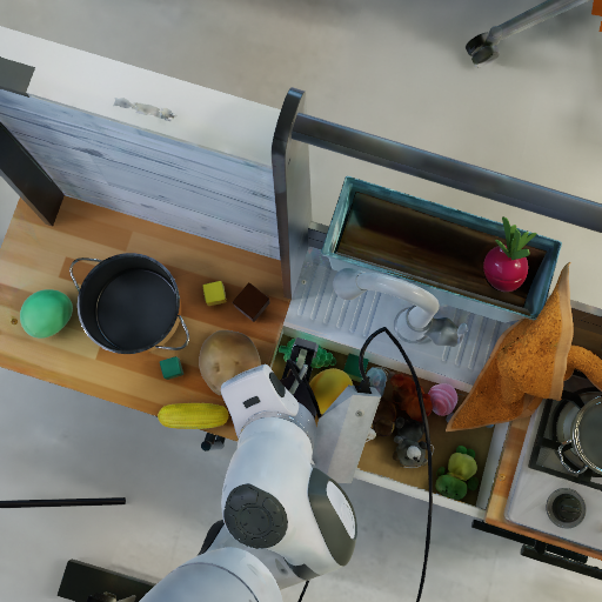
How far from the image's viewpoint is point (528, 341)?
0.94m

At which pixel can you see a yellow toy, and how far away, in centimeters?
(207, 410), 108.1 centimeters

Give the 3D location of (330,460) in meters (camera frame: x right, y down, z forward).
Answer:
(0.037, 0.194, 1.031)

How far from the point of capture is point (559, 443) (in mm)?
1067

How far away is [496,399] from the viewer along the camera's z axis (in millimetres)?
1104

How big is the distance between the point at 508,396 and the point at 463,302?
132 millimetres

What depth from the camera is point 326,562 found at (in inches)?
36.20

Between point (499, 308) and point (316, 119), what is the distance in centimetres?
41.1

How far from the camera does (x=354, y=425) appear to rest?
3.321ft

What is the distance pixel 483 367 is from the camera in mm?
1087

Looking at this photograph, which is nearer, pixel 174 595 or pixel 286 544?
pixel 174 595

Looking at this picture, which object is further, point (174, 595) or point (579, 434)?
point (579, 434)

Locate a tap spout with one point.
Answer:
[349, 285]

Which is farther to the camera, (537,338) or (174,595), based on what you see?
(537,338)

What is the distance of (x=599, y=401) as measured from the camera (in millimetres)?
1044

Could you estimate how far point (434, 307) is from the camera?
0.94 meters

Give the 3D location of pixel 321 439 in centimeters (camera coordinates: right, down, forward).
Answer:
(2.5, 16.8, 102.4)

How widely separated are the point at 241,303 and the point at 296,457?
0.833 feet

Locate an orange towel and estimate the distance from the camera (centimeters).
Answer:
(510, 368), 94.8 centimeters

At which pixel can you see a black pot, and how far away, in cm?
[118,298], 113.3 cm

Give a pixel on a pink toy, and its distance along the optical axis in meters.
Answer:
(441, 398), 1.166 meters

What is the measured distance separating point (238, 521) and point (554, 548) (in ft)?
2.64
